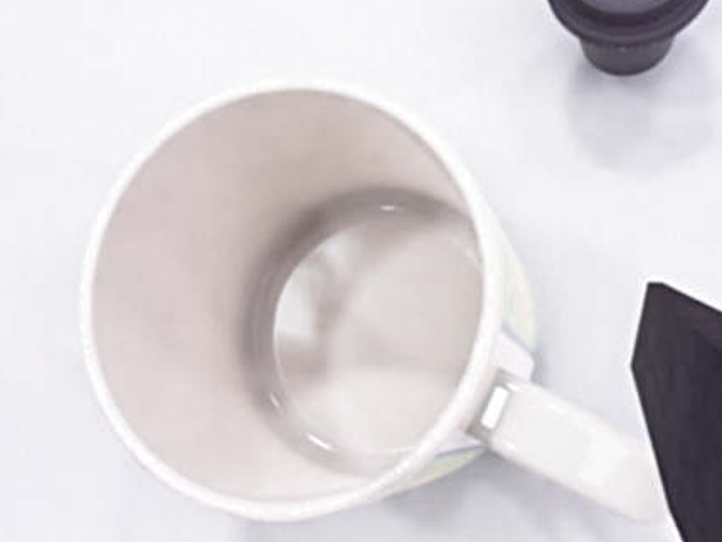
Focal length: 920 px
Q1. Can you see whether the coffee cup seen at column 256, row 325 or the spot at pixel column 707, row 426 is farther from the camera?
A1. the coffee cup seen at column 256, row 325

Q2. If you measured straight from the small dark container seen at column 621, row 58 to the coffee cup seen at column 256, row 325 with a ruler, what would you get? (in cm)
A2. 11.3cm

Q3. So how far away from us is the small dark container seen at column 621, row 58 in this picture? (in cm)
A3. 22.6cm

